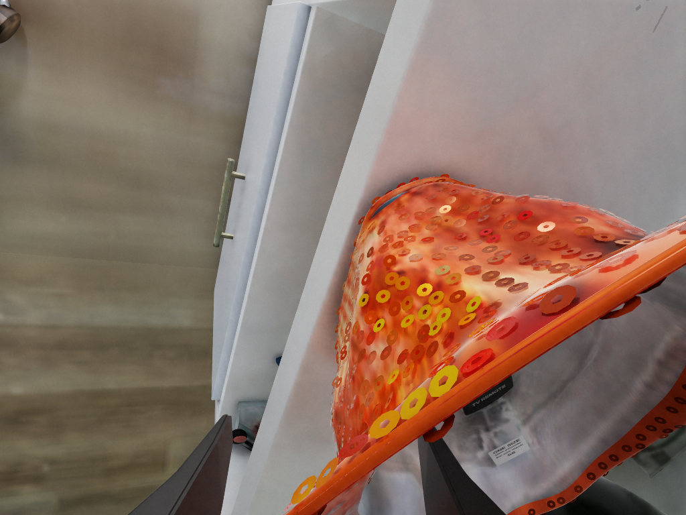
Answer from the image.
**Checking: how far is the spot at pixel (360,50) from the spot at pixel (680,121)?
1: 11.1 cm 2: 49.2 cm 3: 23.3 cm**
3

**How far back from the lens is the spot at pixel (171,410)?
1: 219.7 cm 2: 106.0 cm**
2

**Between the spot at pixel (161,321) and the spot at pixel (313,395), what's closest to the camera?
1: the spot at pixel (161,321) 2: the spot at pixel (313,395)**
2

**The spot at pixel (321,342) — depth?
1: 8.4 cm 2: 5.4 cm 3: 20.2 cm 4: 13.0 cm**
3

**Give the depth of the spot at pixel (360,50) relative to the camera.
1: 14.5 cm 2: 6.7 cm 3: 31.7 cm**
3

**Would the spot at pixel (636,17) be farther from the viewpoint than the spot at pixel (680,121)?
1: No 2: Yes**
1

